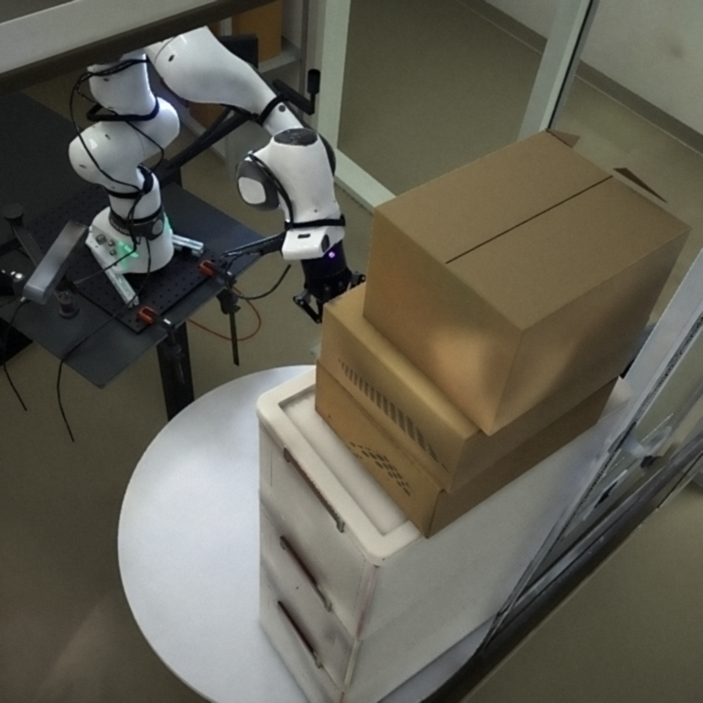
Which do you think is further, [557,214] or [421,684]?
[421,684]

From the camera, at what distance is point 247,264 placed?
2038 mm

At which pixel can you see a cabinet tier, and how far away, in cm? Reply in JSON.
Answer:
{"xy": [276, 558], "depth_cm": 139.1}

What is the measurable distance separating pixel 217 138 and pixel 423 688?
1462 mm

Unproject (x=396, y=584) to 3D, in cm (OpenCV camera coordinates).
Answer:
(6.2, 31.8, 110.6)

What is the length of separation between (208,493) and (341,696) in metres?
0.65

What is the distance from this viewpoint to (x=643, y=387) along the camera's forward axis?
1.59m

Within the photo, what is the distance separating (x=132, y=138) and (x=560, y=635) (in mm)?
1933

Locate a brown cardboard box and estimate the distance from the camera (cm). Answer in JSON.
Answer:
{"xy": [547, 298], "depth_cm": 75.6}

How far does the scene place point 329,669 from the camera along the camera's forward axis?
55.71 inches

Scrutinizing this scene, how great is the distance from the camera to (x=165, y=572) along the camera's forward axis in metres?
1.80

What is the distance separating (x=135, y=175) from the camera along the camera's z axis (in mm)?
1723

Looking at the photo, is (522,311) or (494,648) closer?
(522,311)

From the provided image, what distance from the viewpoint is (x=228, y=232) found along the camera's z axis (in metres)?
2.10

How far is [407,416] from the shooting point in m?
0.92

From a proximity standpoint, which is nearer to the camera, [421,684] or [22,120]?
[421,684]

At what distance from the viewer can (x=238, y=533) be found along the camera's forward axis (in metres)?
1.88

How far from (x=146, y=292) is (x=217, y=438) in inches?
15.79

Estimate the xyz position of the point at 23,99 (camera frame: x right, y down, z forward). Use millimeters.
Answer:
(-958, -736, 2368)
